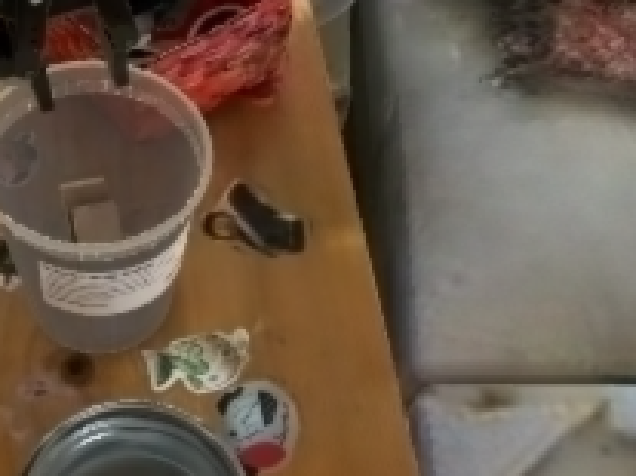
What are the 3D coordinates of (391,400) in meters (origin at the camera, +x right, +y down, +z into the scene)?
(0.042, 0.096, 0.568)

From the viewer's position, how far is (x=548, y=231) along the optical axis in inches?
53.89

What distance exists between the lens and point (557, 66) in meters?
1.457

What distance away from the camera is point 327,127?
0.674 metres

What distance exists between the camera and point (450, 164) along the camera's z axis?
1.430 meters

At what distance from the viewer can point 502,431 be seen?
121.3cm

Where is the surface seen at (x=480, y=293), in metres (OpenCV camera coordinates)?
(0.217, 0.076, 1.316)

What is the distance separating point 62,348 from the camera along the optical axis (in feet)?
1.808

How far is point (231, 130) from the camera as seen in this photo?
0.659m

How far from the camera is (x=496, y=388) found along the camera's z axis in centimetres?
125.2

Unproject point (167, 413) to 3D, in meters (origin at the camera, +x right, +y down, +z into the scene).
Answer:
(-0.066, 0.076, 0.412)

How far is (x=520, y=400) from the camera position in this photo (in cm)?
123.9
